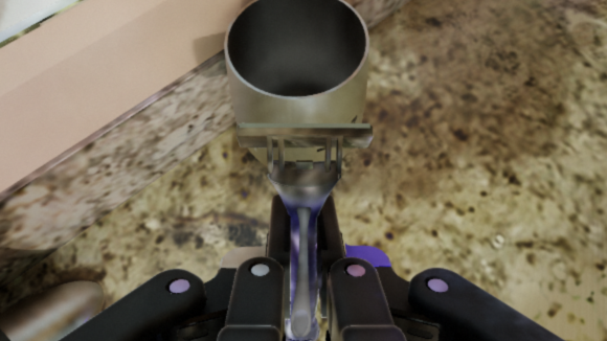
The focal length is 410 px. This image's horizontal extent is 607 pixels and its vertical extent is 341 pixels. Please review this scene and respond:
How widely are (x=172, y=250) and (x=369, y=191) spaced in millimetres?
146

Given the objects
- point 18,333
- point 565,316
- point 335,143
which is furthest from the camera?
point 565,316

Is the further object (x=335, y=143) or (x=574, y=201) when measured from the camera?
(x=574, y=201)

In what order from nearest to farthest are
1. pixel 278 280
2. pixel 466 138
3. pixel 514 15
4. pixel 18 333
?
pixel 278 280
pixel 18 333
pixel 466 138
pixel 514 15

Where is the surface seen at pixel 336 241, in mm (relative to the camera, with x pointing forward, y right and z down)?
(115, 9, 20)

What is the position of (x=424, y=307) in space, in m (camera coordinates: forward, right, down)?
(0.092, 0.027, 0.030)

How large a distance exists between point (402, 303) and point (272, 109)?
13.9 cm

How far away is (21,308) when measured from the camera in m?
0.253

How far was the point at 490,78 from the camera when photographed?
1.122ft

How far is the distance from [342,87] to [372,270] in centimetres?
12.8

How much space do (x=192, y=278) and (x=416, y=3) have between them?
0.358 m

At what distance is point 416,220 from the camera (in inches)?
11.47

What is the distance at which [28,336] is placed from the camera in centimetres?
24.2

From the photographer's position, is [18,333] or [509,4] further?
[509,4]

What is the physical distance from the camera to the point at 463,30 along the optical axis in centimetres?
36.4

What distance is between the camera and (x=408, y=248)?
11.13 inches

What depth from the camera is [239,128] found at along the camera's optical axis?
0.388ft

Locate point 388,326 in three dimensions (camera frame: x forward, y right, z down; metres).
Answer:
(0.080, 0.016, 0.030)

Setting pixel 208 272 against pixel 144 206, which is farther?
pixel 144 206

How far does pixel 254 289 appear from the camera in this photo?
3.70 inches

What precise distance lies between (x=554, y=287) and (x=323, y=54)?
0.215 m

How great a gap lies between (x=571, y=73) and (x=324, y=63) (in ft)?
0.692

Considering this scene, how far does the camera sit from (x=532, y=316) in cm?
26.4
